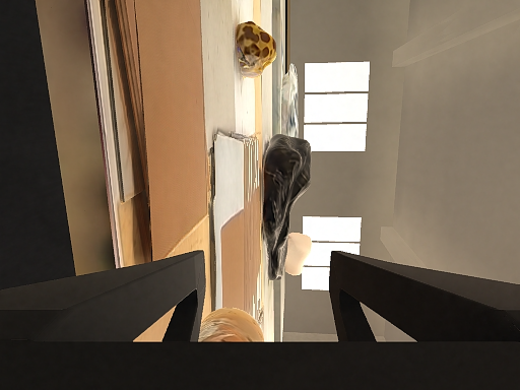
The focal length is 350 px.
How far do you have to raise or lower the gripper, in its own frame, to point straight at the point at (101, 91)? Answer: The TCP, moving up or down in the tool frame to center on the point at (101, 91), needs to go 2.2 inches up.
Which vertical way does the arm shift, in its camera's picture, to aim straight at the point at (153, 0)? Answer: For pointing at the point at (153, 0), the required shift in the wrist image is up.
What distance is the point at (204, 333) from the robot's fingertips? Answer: Distance from the claw tips to the point at (204, 333) is estimated at 7.0 inches.
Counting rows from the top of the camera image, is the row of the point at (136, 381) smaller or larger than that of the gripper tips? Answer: The row number is larger for the point at (136, 381).
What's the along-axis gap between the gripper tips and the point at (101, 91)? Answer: The approach-axis offset between the TCP and the point at (101, 91) is 2.7 inches.
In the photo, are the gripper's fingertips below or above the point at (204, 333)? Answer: The gripper's fingertips appear above the point at (204, 333) in the photo.
